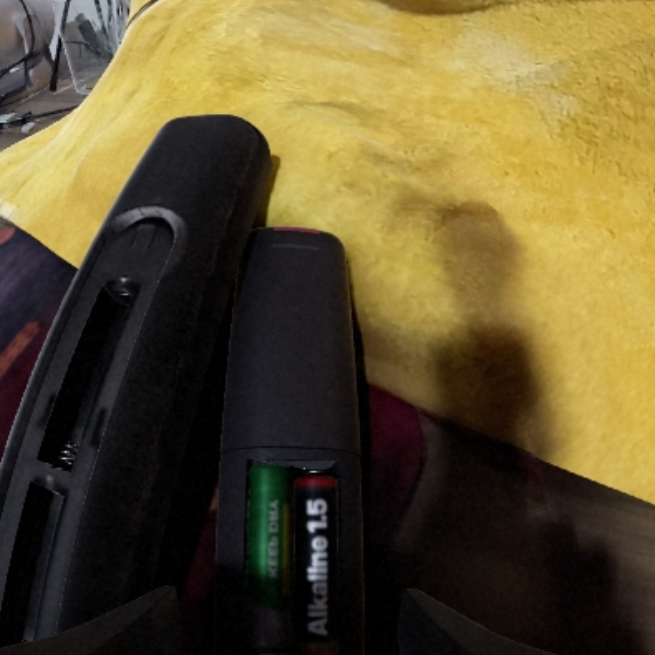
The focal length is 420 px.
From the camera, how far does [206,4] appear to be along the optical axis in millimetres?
168

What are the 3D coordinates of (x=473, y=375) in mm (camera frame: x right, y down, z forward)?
(47, 15, 129)

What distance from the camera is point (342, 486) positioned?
0.306 ft

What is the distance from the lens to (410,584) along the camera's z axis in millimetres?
98

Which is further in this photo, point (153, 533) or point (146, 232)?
point (146, 232)

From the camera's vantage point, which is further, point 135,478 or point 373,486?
point 373,486

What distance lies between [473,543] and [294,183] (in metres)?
0.130

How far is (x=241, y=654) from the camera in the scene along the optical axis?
70mm

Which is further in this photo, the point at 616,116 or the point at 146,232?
the point at 616,116

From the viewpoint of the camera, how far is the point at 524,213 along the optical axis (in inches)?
6.37

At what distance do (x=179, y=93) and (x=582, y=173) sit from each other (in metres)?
0.196

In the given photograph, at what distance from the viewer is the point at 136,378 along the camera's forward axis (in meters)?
0.085

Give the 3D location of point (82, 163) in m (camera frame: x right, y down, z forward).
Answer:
(-0.114, -0.077, 0.164)

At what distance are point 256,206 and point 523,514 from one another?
0.422ft

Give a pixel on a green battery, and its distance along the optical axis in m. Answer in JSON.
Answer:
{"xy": [264, 571], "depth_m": 0.080}

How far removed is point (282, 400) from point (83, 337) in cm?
5.3

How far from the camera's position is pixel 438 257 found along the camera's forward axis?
0.144 metres

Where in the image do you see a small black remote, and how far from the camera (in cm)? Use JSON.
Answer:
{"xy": [292, 319], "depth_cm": 11.2}

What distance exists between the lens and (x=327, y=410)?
0.328 ft
